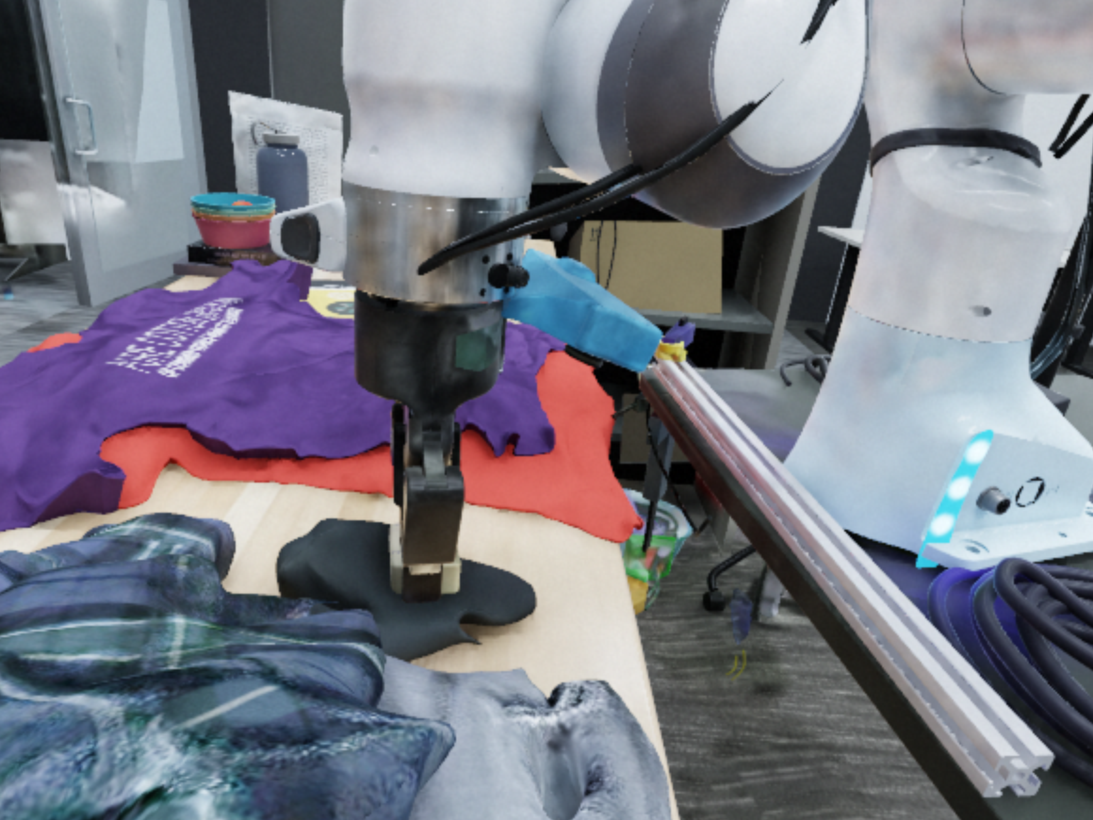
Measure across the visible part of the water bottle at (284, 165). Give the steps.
Actual span ≈ 8.6 cm
Edge pixels: (256, 168), (307, 163)
Span in the image = √((307 − 256)² + (168 − 163)²) = 51 px
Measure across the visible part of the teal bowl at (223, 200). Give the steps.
Actual span ≈ 12.6 cm
Edge pixels: (190, 201), (274, 201)
Span in the image = 274 − 190 = 84 px
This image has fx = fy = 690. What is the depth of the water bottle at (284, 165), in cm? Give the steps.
Distance from the camera = focal length × actual span ÷ span in the image = 690 × 8.6 ÷ 51 = 116.4 cm
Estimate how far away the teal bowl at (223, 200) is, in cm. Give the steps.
Distance from the camera = focal length × actual span ÷ span in the image = 690 × 12.6 ÷ 84 = 103.5 cm
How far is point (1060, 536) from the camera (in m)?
0.47
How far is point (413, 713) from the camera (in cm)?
25.9
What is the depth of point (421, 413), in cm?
33.1
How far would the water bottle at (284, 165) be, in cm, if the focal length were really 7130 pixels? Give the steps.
Distance from the camera = focal length × actual span ÷ span in the image = 7130 × 8.6 ÷ 51 = 1202.3 cm
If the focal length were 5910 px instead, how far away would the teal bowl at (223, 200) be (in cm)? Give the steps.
Distance from the camera = focal length × actual span ÷ span in the image = 5910 × 12.6 ÷ 84 = 886.5 cm
